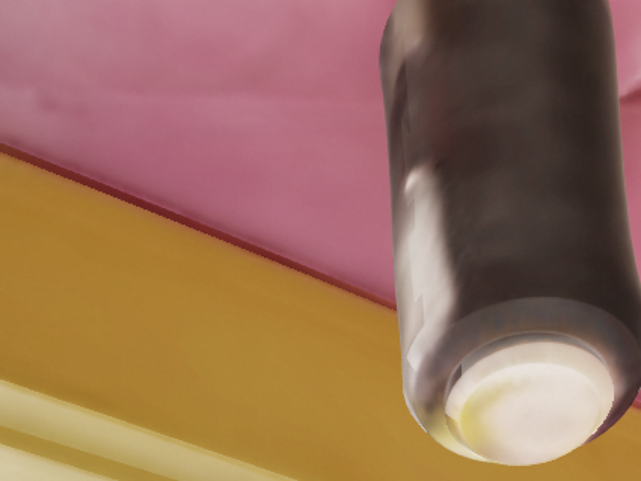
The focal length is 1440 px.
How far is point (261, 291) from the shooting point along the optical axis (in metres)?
0.33

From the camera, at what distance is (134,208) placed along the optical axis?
333 millimetres

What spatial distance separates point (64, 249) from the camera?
0.31 meters

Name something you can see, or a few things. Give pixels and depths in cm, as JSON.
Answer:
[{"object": "black thread cone", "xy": [490, 137], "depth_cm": 26.1}]

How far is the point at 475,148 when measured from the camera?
0.856 feet

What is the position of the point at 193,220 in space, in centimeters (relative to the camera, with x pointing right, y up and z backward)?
(-3.0, 0.5, -34.5)

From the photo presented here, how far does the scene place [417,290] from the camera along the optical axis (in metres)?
0.25

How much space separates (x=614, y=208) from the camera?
0.844ft

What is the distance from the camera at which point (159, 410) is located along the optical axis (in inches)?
11.28

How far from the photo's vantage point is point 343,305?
0.35 m

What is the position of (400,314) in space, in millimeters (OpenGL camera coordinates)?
(14, -13, -258)
